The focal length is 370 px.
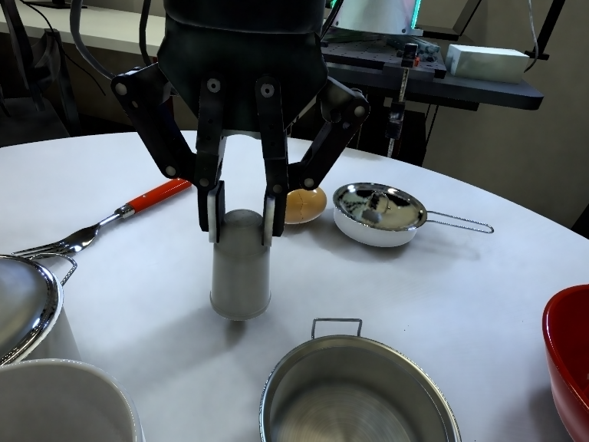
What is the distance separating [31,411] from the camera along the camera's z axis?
139 millimetres

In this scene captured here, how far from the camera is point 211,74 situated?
17.2 cm

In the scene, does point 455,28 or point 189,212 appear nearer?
point 189,212

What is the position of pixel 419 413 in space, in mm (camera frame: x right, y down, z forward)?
(72, 111, 210)

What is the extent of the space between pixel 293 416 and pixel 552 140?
70.61 inches

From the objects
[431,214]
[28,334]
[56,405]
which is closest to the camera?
[56,405]

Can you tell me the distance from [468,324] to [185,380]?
21.9 cm

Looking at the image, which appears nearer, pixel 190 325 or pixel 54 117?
pixel 190 325

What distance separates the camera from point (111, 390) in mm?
125

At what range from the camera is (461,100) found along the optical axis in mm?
612

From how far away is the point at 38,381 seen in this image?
13.2 cm

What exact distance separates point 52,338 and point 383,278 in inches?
9.89

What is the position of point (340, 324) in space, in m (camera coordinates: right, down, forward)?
(0.035, 0.080, 0.283)

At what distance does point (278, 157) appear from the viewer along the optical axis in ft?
0.65

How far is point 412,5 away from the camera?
0.64 metres

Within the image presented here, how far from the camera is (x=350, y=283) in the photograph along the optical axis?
1.059 feet

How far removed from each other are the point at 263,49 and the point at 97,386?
0.16 metres

